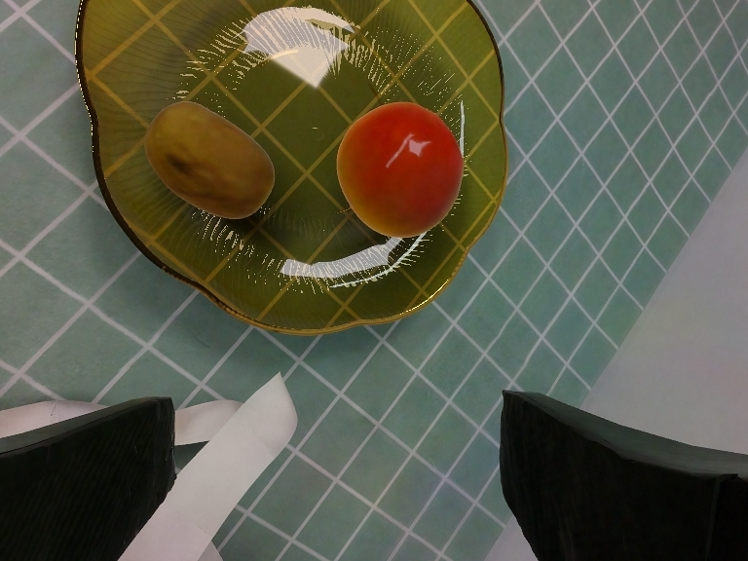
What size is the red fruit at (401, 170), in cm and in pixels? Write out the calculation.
True size ≈ 7.2 cm
Edges: (364, 115), (437, 223)
Size in pixels = sqrt((437 - 364)^2 + (223 - 115)^2) = 130 px
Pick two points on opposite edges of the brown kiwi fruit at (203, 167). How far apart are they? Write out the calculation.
True size ≈ 4.7 cm
Edges: (183, 199), (233, 123)
Size in pixels = sqrt((233 - 183)^2 + (199 - 123)^2) = 91 px
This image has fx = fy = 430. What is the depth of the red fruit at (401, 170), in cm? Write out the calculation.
Distance from the camera = focal length * true size / size in pixels = 430 * 7.2 / 130 = 23.8 cm
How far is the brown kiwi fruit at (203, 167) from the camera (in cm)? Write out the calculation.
Distance from the camera = focal length * true size / size in pixels = 430 * 4.7 / 91 = 22.2 cm
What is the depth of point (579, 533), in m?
0.072
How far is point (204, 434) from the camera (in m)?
0.232
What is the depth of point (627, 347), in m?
0.402
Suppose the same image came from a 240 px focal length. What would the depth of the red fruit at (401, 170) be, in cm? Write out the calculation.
Distance from the camera = focal length * true size / size in pixels = 240 * 7.2 / 130 = 13.3 cm
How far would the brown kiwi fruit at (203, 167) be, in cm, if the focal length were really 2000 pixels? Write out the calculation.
Distance from the camera = focal length * true size / size in pixels = 2000 * 4.7 / 91 = 103.3 cm
